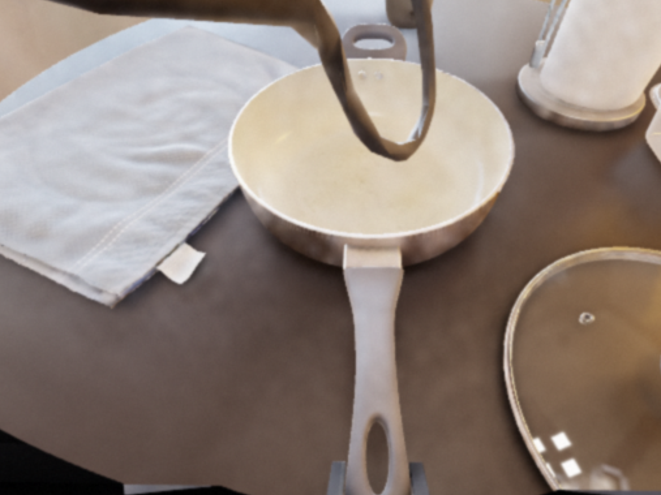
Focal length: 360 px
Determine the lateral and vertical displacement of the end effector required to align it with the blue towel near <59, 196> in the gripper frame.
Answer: Left: 33.3 cm; up: 18.4 cm.
